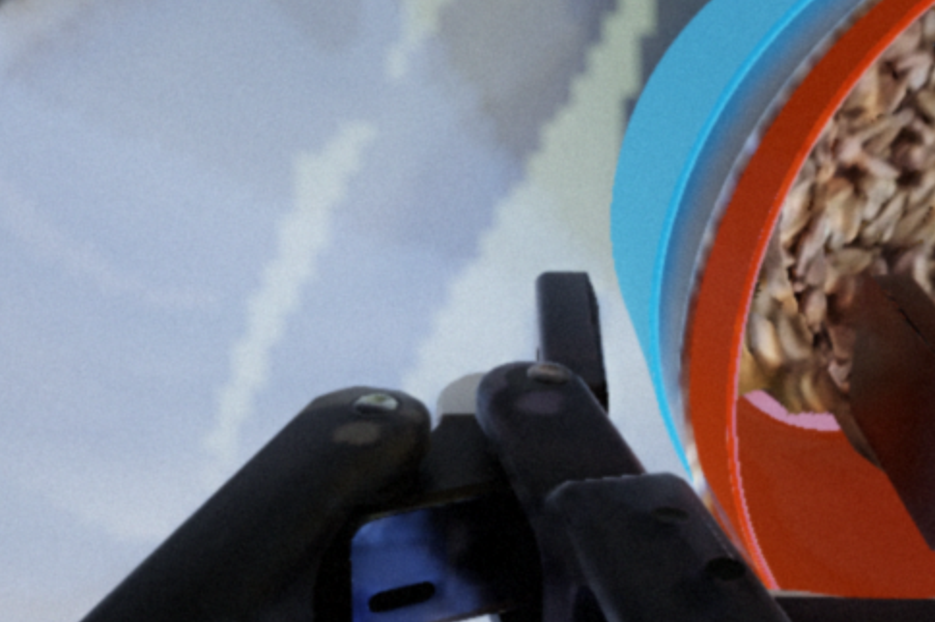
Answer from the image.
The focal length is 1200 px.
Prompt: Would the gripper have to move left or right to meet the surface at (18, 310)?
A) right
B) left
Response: B) left

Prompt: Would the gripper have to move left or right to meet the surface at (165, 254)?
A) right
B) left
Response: B) left

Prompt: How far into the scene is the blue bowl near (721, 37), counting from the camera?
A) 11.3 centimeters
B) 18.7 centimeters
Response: B) 18.7 centimeters

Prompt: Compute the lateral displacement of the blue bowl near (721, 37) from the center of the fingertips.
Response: 0.4 centimeters right

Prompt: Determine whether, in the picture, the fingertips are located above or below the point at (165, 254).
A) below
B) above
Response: A) below

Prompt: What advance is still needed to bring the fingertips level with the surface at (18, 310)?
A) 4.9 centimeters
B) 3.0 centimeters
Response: B) 3.0 centimeters

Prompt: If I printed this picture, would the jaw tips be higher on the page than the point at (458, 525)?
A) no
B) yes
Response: B) yes

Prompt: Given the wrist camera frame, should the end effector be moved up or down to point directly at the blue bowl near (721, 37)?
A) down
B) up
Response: B) up

